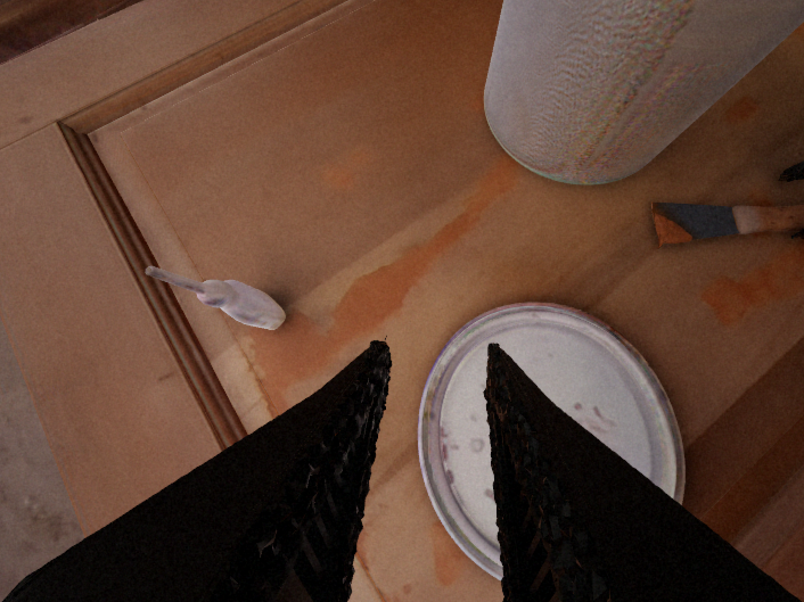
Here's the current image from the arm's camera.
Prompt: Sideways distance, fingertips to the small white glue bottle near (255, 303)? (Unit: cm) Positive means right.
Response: -12.4

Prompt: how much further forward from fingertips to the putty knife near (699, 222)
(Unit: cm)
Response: 17.5

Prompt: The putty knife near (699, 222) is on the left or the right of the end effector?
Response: right

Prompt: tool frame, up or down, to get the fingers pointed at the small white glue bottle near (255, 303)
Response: down

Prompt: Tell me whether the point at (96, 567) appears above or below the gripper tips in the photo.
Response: Below

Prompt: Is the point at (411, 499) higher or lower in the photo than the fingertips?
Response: Lower

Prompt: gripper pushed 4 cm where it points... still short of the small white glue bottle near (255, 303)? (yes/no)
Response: Yes

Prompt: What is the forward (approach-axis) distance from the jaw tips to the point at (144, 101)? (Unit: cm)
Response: 25.3

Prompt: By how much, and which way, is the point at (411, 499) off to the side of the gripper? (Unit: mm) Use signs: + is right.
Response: -18

